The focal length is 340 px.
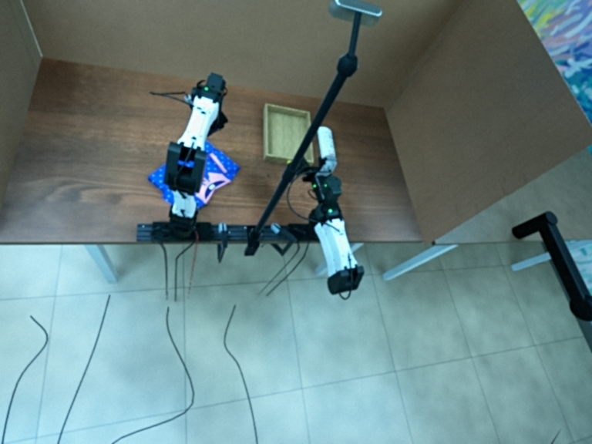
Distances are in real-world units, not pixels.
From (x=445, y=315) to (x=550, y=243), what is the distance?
913 millimetres

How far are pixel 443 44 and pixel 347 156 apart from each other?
623 millimetres

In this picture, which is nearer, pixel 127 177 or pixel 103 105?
pixel 127 177

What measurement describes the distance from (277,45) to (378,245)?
147.7cm

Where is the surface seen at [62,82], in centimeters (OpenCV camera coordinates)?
(-92.2, -55.0, 133.5)

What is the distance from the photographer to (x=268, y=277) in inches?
80.13

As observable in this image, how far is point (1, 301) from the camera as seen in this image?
5.198 feet

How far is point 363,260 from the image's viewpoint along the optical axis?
7.523 ft

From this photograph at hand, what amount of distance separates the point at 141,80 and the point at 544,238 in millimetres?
1990

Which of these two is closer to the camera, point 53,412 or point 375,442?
point 53,412

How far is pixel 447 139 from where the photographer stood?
1.429 metres

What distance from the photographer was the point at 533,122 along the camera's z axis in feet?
3.555

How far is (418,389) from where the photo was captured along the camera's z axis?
6.654 feet

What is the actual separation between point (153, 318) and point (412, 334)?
5.112 ft

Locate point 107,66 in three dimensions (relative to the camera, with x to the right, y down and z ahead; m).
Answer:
(-0.797, -0.657, 1.428)

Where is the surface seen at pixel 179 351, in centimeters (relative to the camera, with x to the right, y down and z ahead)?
(-59.3, 66.0, 172.5)

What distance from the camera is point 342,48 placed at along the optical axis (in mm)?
1493

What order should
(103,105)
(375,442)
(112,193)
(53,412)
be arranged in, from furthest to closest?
(375,442), (53,412), (103,105), (112,193)

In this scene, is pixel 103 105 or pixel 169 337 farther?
pixel 169 337

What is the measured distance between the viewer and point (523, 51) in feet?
3.672

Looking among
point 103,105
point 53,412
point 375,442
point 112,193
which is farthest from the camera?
point 375,442

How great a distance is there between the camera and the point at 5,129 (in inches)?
42.83

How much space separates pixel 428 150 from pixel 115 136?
4.341 ft
